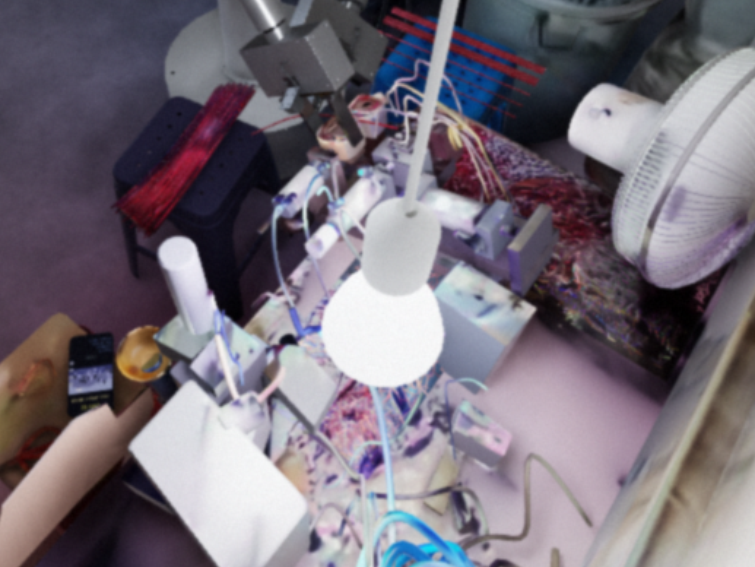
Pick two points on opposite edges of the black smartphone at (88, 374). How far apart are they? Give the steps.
Physical size ≈ 8.3 cm
Endpoints: (69, 374), (113, 374)
Size in pixels = 113 − 69 = 44 px
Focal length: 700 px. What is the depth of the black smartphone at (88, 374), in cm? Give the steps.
Distance from the camera = focal length × physical size / size in pixels = 700 × 8.3 / 44 = 132.0 cm
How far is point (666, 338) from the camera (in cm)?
101.9
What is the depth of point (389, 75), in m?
1.676
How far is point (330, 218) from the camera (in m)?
0.919
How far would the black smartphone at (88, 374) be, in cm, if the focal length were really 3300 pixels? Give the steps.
Distance from the camera = focal length × physical size / size in pixels = 3300 × 8.3 / 44 = 622.5 cm
